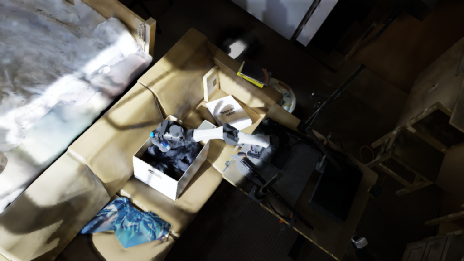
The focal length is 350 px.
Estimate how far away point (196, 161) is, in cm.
221.0
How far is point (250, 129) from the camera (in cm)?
267.1
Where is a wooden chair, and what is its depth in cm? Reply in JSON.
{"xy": [399, 151], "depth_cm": 285.4}
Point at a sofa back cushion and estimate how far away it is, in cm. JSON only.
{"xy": [104, 153], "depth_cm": 196.8}
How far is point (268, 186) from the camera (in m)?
1.81
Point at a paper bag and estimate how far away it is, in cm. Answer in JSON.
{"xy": [239, 120], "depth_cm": 257.6}
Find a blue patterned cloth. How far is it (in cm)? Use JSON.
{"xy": [136, 222], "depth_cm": 216.3}
